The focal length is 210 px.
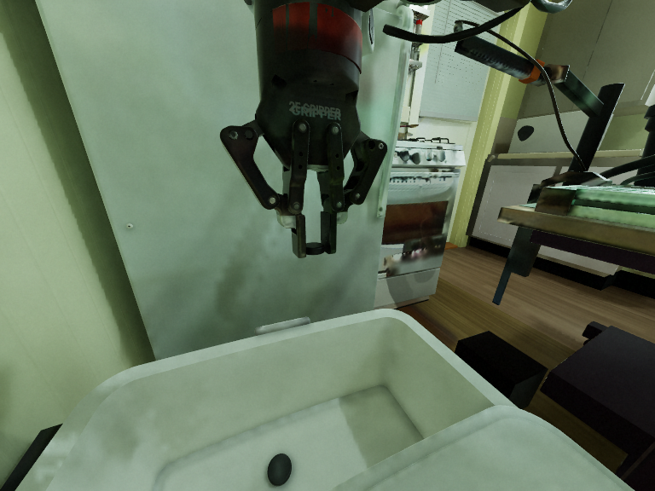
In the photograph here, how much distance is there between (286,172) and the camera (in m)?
0.173

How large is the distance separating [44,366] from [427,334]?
22.92 inches

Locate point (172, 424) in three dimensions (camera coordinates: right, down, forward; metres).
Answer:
(-0.183, 0.211, 0.254)

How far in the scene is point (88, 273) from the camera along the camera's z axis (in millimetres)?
452

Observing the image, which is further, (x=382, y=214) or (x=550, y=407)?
(x=550, y=407)

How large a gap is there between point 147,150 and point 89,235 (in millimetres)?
239

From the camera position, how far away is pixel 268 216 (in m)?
0.572

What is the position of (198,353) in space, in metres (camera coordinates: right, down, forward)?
(-0.159, 0.133, 0.264)

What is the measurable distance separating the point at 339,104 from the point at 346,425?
39.4 cm

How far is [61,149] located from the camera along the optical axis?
1.391 feet

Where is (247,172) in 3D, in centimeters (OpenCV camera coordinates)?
(-5.5, -5.1, 14.9)

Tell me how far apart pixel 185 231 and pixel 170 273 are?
11.2cm

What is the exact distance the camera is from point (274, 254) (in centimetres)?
61.5

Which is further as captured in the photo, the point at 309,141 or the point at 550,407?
the point at 550,407

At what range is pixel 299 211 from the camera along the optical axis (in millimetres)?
171

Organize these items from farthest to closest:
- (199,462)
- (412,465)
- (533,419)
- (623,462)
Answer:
(623,462)
(199,462)
(533,419)
(412,465)

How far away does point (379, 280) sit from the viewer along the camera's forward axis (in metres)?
1.172

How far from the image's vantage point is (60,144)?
0.423 meters

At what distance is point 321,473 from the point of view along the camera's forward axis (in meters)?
0.259

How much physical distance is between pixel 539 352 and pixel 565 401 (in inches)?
18.67

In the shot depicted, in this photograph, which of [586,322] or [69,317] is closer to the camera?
[69,317]

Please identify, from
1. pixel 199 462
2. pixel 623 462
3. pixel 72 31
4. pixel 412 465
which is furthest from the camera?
pixel 623 462

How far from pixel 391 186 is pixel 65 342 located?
3.572ft
